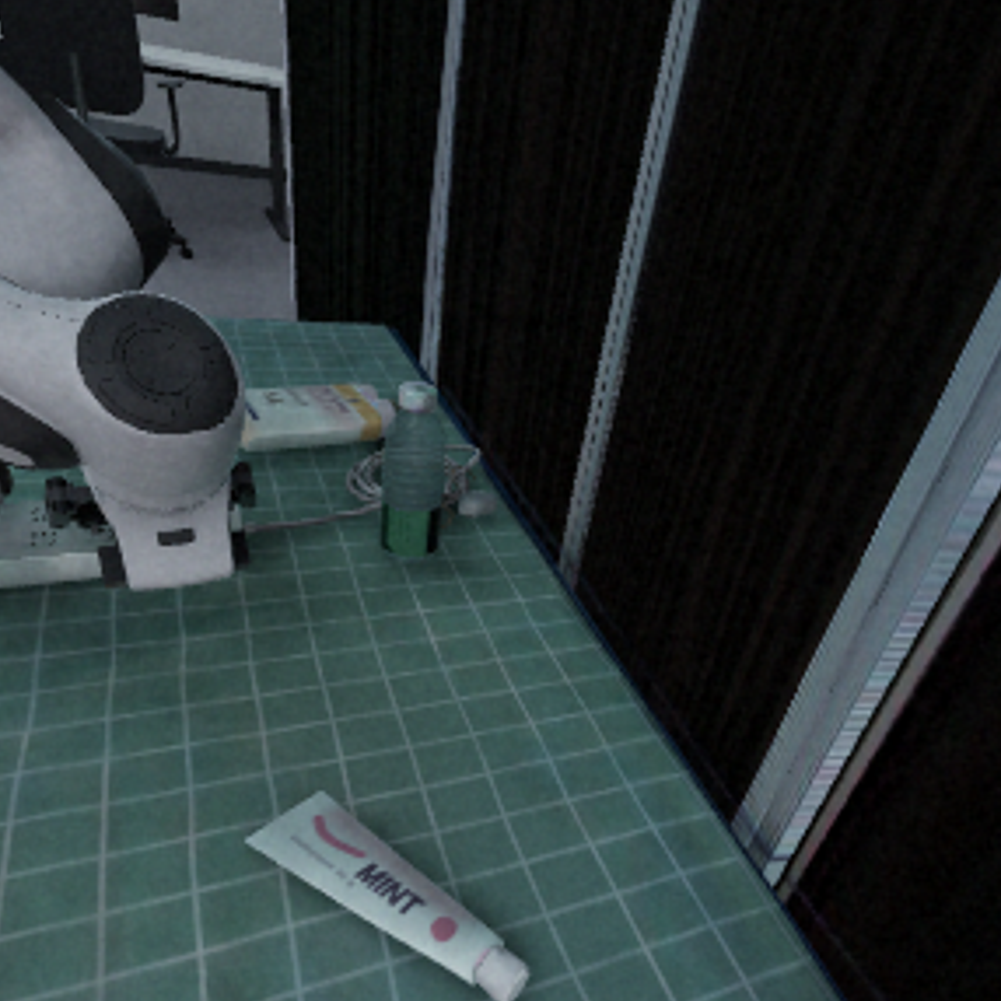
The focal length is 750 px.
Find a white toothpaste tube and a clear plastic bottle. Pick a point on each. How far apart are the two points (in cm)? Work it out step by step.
White toothpaste tube: pixel (435, 918), depth ≈ 42.3 cm
Clear plastic bottle: pixel (418, 446), depth ≈ 66.7 cm
Offset in the image plane ≈ 31.9 cm
Depth offset = 66.7 − 42.3 = 24.4 cm
Total distance = √(offset in the image plane² + depth offset²) = √(31.9² + 24.4²) = 40.2 cm
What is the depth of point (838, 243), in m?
0.61
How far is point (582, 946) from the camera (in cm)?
45.0
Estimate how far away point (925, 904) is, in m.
0.73
